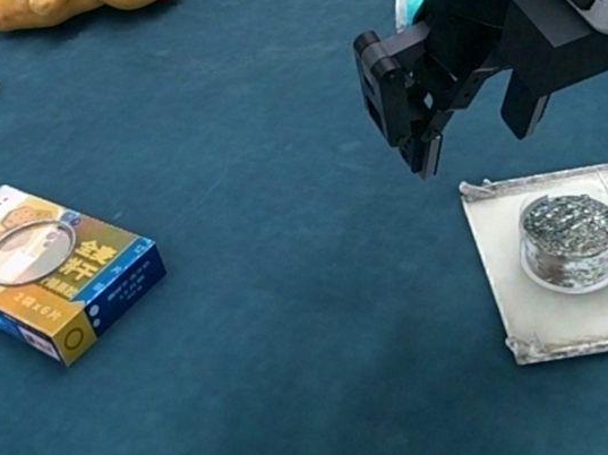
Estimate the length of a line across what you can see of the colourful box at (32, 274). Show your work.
Physical size ≈ 9.1 cm
Endpoints: (1, 329), (69, 209)
Size in the image = √((69 − 1)² + (329 − 209)²) = 138 px
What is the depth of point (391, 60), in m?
0.351
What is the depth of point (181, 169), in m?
0.629
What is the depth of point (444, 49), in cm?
35.5
